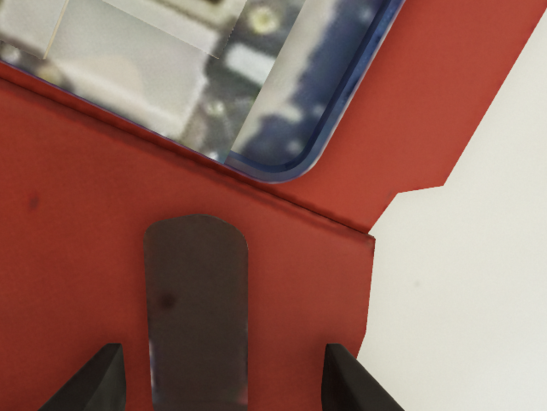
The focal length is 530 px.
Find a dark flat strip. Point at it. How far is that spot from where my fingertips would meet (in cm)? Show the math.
Where the fingertips would meet: pixel (224, 367), depth ≈ 10.6 cm
Dark flat strip: pixel (197, 283), depth ≈ 10.2 cm
Ahead = object depth - fingertip depth = 10.2 - 10.6 = -0.4 cm
Right of the fingertips ≈ -0.5 cm
Down from the fingertips ≈ -1.8 cm
Distance = √(ahead² + right² + down²) = √((-0.4)² + (-0.5)² + (-1.8)²) = 1.9 cm
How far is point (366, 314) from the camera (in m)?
0.107
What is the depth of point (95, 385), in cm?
8.4
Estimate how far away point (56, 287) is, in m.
0.105
